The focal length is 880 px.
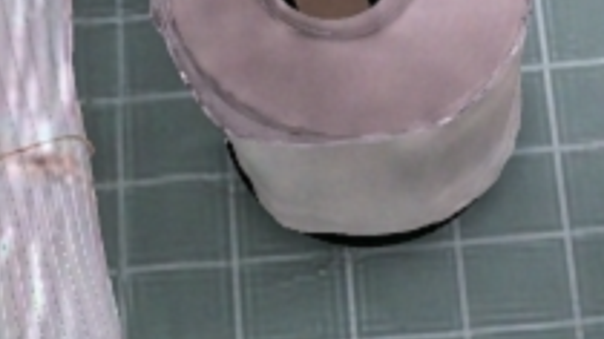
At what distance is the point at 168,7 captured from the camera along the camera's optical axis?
29.3 centimetres

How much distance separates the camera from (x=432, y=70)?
27.1 centimetres

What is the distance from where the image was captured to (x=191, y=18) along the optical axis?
0.289 m

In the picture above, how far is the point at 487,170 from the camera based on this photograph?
1.127ft

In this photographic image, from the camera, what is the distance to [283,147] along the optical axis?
0.271 metres

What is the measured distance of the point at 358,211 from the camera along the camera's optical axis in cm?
33.1

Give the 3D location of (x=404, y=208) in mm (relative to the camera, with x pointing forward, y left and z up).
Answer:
(329, -39, -15)

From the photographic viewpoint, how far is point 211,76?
0.281 meters

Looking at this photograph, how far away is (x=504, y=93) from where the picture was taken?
0.945 feet

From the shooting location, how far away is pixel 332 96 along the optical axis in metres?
0.273
